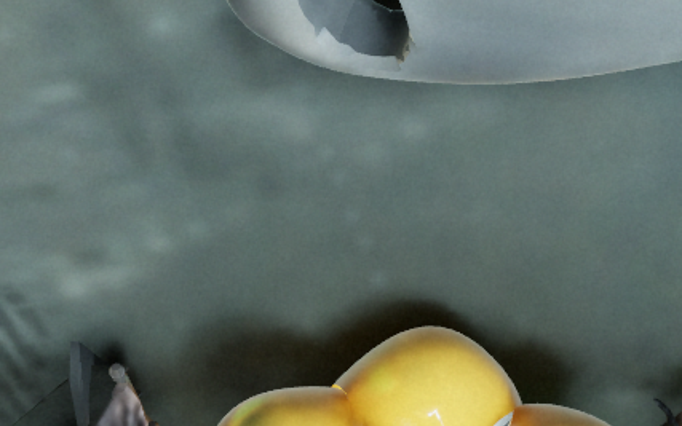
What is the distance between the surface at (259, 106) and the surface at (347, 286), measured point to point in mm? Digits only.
26

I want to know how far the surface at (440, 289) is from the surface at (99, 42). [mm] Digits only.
45

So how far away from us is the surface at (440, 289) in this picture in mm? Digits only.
133

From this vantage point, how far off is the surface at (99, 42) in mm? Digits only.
112

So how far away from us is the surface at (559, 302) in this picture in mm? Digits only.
133

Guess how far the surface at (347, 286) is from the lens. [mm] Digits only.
133

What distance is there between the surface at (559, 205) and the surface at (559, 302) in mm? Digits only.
15

